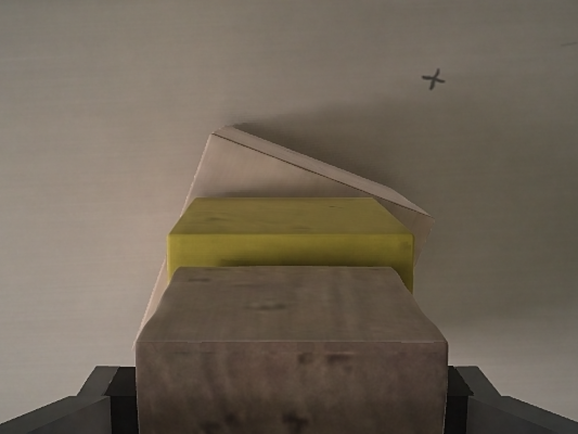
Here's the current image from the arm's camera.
nearer item, point <475, 13> vs the largest wooden cube seen at <236, 150>:
The largest wooden cube seen at <236, 150>.
depth at point <195, 148>:
11.8 inches.
distant one of point <238, 388>, point <541, 4>:
Point <541, 4>.
distance from camera to point <26, 198>:
11.8 inches.
depth to point <410, 305>:
4.9 inches.
point <233, 179> camera depth:
8.7 inches.
true distance the largest wooden cube seen at <236, 150> to point <195, 148>:
3.3 inches.
Euclidean distance point <26, 198> to point <410, 305>:
8.9 inches.
